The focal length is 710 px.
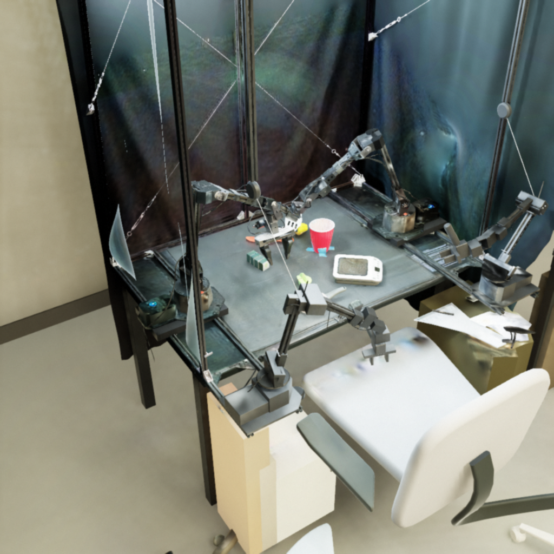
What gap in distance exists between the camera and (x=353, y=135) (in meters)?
3.13

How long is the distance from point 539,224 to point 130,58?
1559 mm

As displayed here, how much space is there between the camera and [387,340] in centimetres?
212.9

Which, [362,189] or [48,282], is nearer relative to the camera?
[362,189]

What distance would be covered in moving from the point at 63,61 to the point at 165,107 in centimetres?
76.3

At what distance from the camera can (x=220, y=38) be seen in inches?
99.92

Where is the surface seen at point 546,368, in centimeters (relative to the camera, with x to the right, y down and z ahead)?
(118.0, 39.9, 310.9)

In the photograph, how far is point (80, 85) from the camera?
2.34 metres

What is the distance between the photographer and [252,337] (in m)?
2.40

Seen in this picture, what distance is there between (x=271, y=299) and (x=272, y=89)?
839 mm

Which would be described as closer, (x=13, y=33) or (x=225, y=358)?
(x=225, y=358)

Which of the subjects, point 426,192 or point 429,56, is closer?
point 429,56

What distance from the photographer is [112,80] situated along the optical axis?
2.39 m

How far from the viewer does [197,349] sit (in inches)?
80.47

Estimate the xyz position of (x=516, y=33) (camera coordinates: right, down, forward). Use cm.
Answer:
(70.6, -71.7, 209.6)

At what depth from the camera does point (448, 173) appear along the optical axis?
111.85 inches

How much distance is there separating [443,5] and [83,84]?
4.200 feet
